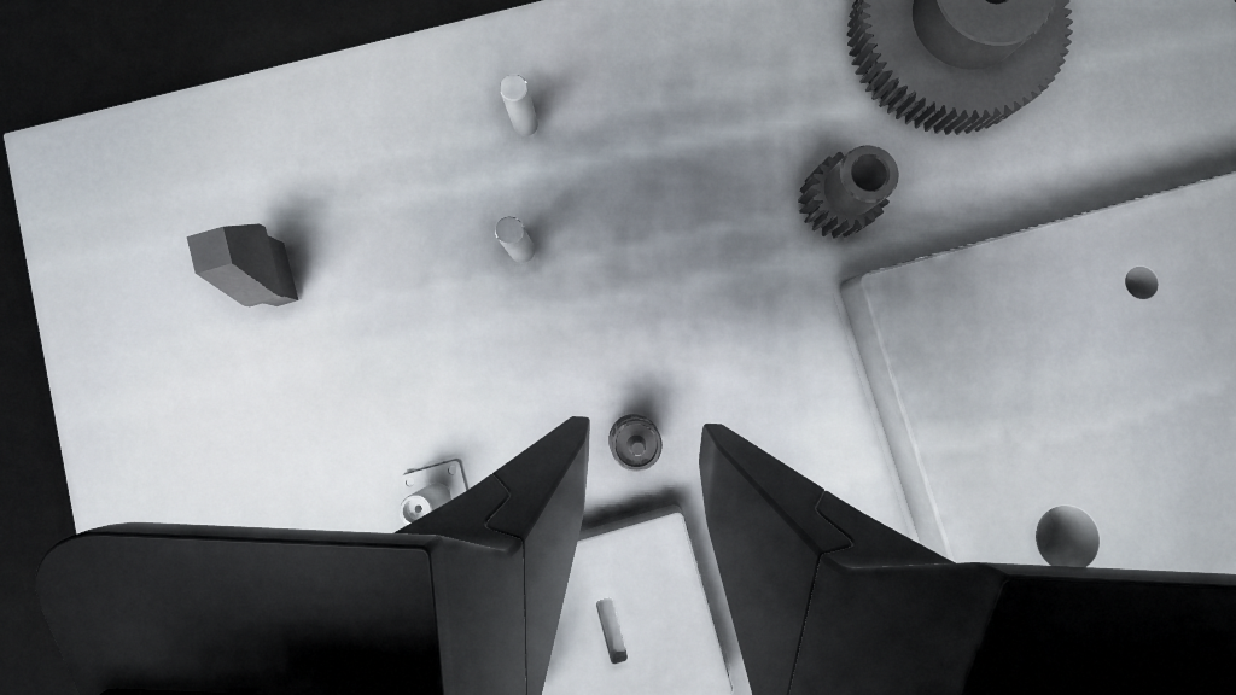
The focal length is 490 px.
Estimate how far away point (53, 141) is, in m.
0.148
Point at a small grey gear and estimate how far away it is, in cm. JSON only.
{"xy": [846, 186], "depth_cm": 12.8}
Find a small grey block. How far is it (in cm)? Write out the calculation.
Location: (232, 270)
Opposite edges: (231, 225), (251, 306)
Size in the image = √((251 - 231)² + (306 - 225)²) = 83 px
Real size ≈ 2.2 cm
Depth = focal length · real size / size in the image = 490 · 2.2 / 83 = 13.0 cm
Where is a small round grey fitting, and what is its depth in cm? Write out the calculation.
Location: (636, 437)
Opposite edges: (612, 454), (657, 431)
Size in the image = √((657 - 612)² + (454 - 431)²) = 51 px
Real size ≈ 1.3 cm
Depth = focal length · real size / size in the image = 490 · 1.3 / 51 = 12.5 cm
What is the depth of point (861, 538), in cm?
6.0
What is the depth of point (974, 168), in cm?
15.1
